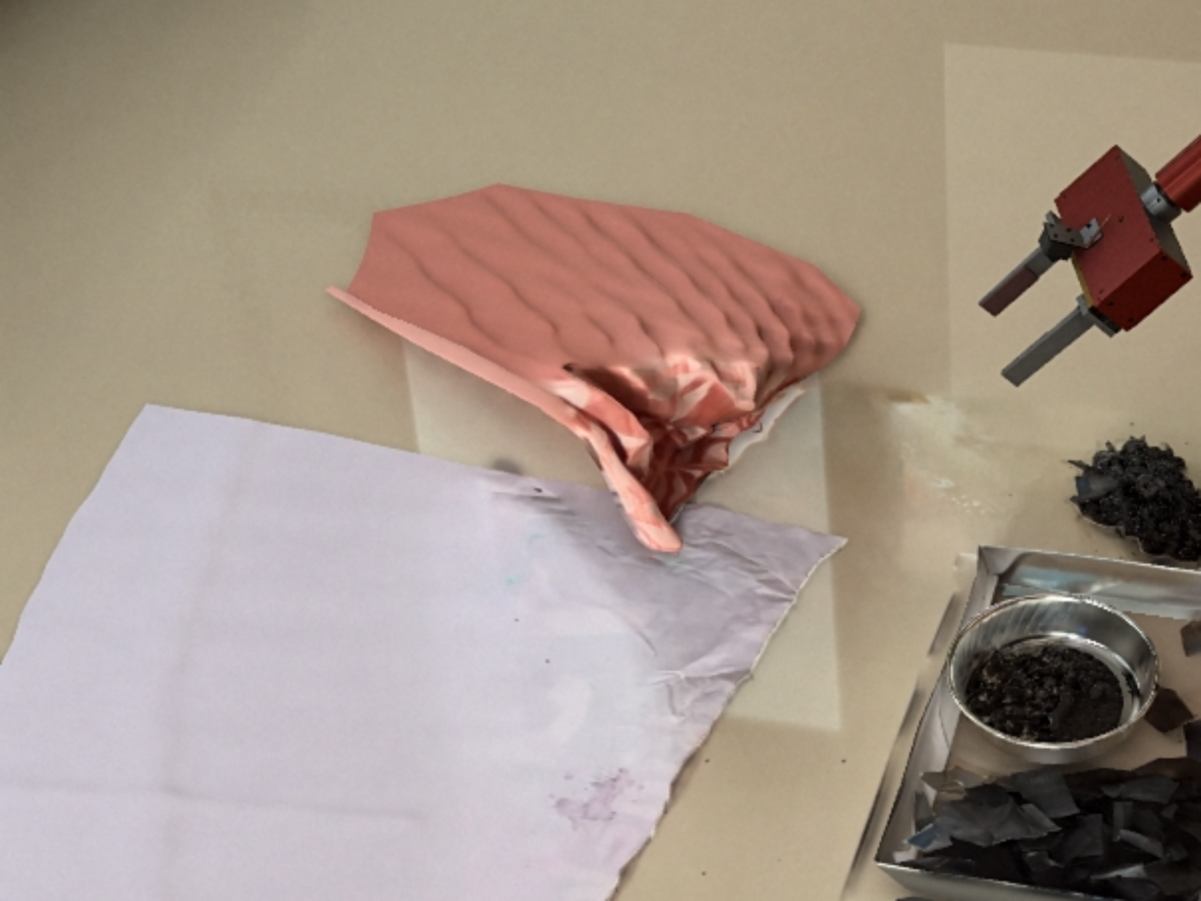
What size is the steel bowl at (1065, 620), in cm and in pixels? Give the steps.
Actual span ≈ 21.2 cm
Edge pixels: (944, 678), (1161, 678)
Span in the image = 1161 - 944 = 217 px
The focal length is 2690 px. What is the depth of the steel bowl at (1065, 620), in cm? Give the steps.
Distance from the camera = focal length × actual span / span in the image = 2690 × 21.2 / 217 = 262.8 cm
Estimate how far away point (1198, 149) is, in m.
2.222
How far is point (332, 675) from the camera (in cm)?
280.9
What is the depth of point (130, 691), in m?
2.811
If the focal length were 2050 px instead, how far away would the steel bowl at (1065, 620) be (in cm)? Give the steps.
Distance from the camera = focal length × actual span / span in the image = 2050 × 21.2 / 217 = 200.3 cm
